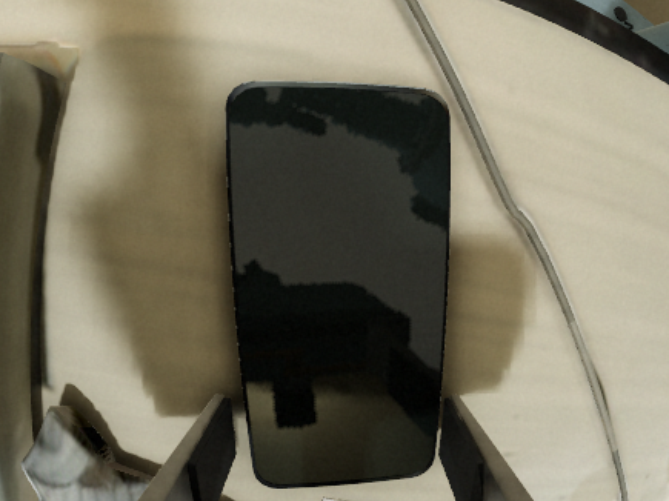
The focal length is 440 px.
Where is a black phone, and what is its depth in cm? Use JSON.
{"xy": [322, 174], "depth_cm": 16.1}
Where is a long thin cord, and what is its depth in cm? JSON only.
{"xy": [480, 136], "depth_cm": 17.0}
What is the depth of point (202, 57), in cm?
15.4
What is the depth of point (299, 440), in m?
0.179
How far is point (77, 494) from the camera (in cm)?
14.6
